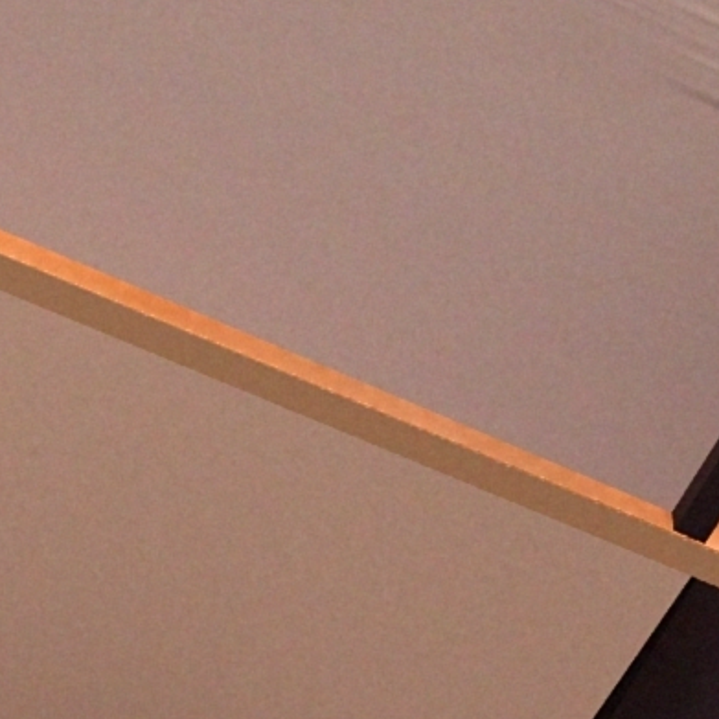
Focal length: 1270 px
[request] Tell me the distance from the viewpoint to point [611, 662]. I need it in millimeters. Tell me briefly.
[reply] 416 millimetres or so.
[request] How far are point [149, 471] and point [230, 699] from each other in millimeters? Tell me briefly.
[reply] Looks like 97 millimetres.
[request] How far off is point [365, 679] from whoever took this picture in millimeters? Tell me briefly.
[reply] Roughly 436 millimetres from the viewpoint.
